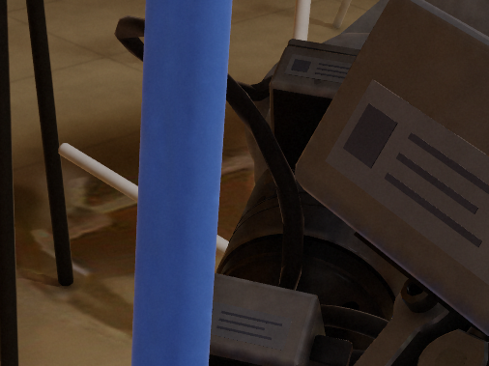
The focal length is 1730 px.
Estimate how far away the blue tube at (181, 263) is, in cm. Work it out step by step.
True span ≈ 2.1 cm
Endpoints: (135, 261), (214, 266)
Span in the image = sqrt((214 - 135)^2 + (266 - 261)^2) = 79 px
Depth = focal length * true span / span in the image = 1730 * 2.1 / 79 = 46.0 cm
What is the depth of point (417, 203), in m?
0.191
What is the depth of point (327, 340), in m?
0.552
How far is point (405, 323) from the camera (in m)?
0.255
